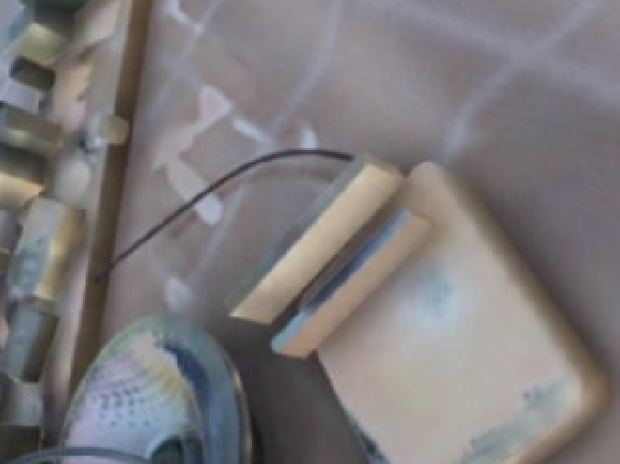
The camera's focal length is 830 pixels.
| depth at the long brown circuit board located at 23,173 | 21.6cm |
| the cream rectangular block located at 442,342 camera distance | 11.4cm |
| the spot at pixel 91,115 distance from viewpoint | 21.3cm |
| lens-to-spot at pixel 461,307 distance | 11.4cm |
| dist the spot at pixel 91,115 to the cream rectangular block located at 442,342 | 13.0cm |
